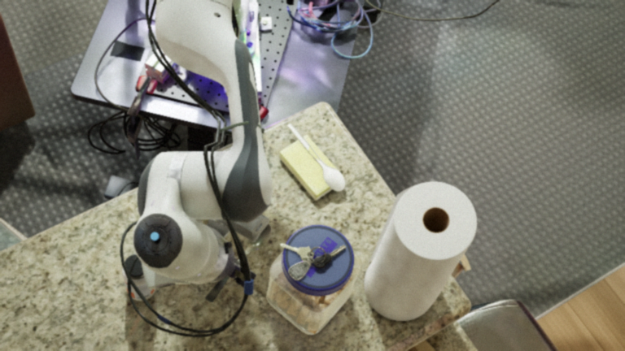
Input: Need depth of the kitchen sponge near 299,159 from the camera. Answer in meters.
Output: About 1.62 meters.
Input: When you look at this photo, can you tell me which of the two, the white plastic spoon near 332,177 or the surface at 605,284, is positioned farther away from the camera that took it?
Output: The surface at 605,284.
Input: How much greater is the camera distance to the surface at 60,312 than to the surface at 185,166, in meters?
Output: About 0.29 meters.
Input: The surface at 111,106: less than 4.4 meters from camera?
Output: Yep.
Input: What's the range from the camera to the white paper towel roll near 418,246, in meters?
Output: About 1.27 meters.
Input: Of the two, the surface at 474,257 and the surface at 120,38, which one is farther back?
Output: The surface at 474,257.
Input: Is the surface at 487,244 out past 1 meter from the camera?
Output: Yep.
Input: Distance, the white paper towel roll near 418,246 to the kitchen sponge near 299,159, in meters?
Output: About 0.42 meters.
